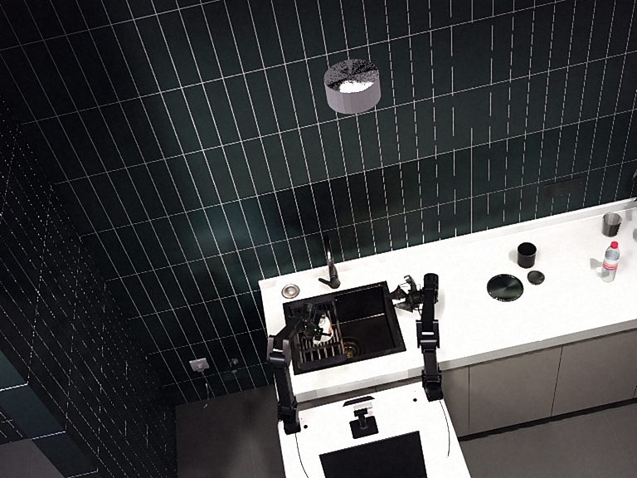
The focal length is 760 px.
Between the black beaker located at [524, 260] and the glass located at [610, 224], what's the distance?

0.49 metres

The cupboard door located at [497, 394] is how far from the camera?

3.50 metres

What's the z-distance of the drain basket located at [342, 357] from the camera?

3.28 metres

Figure out whether the surface at [110, 405] or the surface at [625, 475] is nearer the camera.

the surface at [110, 405]

The black beaker located at [524, 260] — depth?

3.43 metres

What's the depth of the surface at [303, 235] in this frame?

3.40 metres

